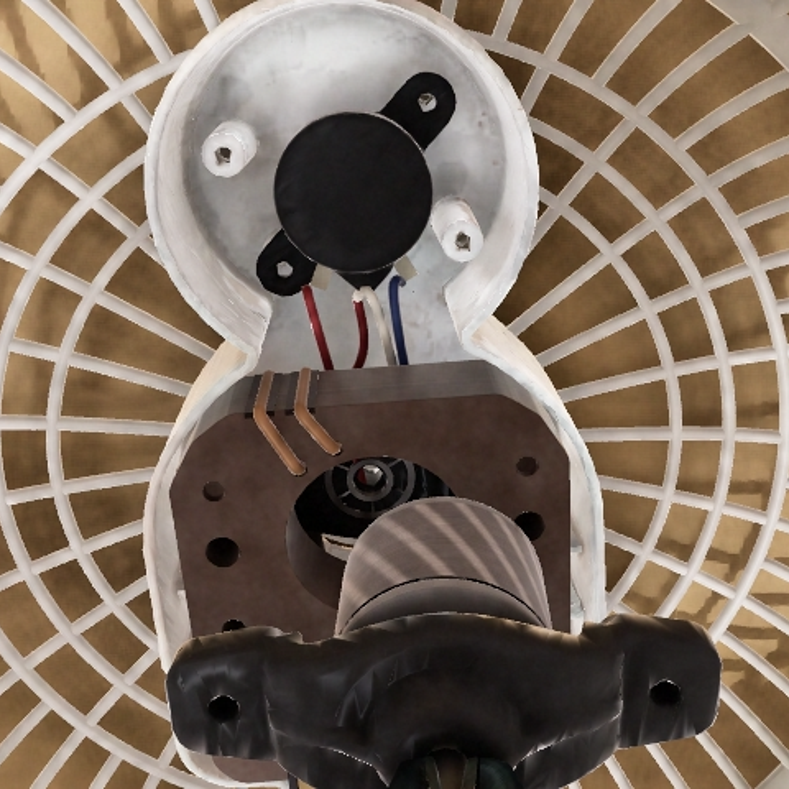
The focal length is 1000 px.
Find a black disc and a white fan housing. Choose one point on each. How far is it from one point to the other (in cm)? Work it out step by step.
Black disc: at (341, 176), depth ≈ 14.5 cm
White fan housing: at (275, 50), depth ≈ 15.2 cm
Gap across the image ≈ 2.3 cm
Depth gap = 15.2 − 14.5 = 0.7 cm
Distance = √(gap across the image² + depth gap²) = √(2.3² + 0.7²) = 2.4 cm
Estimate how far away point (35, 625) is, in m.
0.198
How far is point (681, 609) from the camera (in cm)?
19.9
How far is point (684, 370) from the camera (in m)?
0.176
